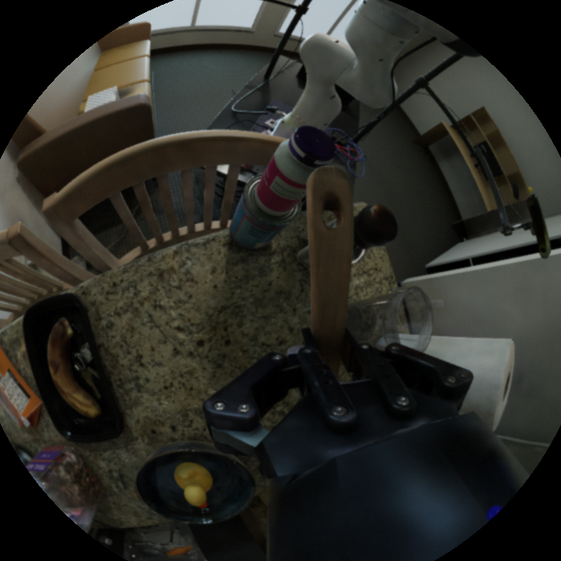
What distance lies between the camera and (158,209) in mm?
1167

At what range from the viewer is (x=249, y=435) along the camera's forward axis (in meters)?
0.066

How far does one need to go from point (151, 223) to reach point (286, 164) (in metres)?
0.384

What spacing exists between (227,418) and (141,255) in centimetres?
56.8

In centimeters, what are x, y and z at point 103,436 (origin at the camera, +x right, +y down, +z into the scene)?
(-26.3, 22.4, 17.4)

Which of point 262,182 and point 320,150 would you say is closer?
point 320,150

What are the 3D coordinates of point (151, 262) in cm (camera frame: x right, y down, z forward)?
(-19.6, -2.9, 28.4)

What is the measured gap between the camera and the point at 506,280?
82.0cm

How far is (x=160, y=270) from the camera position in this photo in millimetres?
288

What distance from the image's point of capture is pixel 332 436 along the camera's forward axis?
0.058 metres

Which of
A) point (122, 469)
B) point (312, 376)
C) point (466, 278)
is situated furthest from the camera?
point (466, 278)

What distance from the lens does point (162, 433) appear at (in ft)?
0.796

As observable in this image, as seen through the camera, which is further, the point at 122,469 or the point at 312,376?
the point at 122,469

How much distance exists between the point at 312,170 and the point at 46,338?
17.82 inches

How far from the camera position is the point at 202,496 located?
18.3 cm

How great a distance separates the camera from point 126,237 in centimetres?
107.0

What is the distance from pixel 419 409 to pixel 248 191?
25.4cm

